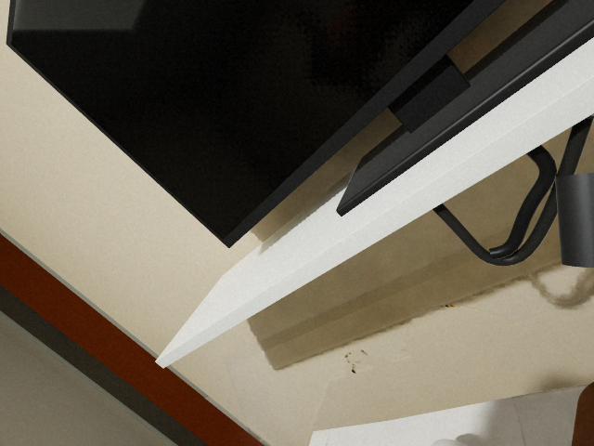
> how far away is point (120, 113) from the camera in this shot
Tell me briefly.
Close to 46.6 cm.
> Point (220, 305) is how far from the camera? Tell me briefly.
It's 51.6 cm away.
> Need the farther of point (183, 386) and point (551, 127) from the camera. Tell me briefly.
Point (183, 386) is the more distant one.
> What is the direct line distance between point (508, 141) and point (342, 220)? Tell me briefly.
Looks like 16.9 cm.
